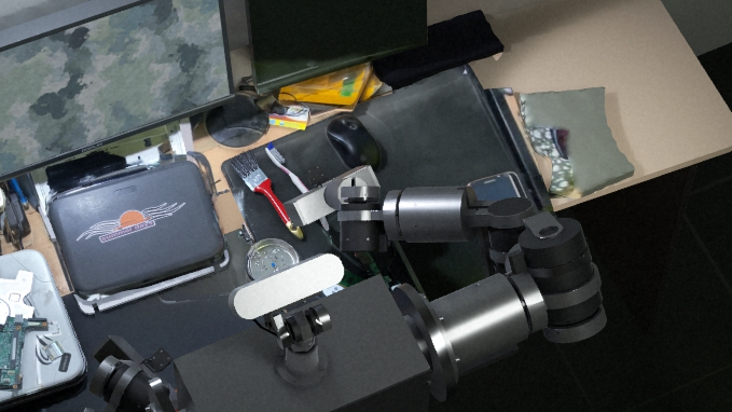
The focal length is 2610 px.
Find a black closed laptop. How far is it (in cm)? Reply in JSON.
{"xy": [134, 250], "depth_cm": 438.1}
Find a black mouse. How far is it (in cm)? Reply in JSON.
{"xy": [351, 135], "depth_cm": 449.5}
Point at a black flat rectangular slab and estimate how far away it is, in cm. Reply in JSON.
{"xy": [538, 192], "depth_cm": 446.5}
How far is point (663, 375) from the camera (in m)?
5.132
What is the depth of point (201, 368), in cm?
358.3
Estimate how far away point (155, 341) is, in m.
4.337
